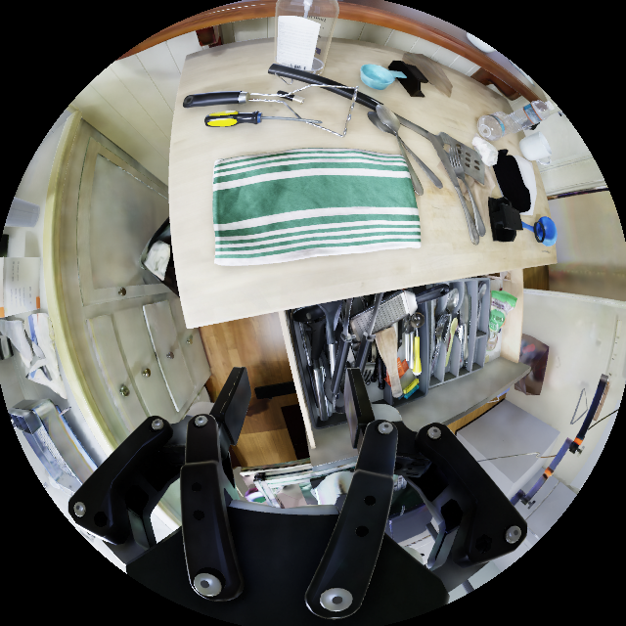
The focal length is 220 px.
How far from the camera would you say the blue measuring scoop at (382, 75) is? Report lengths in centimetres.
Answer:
25.2
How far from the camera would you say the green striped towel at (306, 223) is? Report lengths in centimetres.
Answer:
29.5
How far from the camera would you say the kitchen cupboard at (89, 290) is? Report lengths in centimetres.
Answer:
39.0
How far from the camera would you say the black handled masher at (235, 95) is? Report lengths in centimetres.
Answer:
22.1
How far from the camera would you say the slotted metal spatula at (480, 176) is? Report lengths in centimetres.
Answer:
30.5
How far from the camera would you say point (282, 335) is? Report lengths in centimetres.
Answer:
125.7
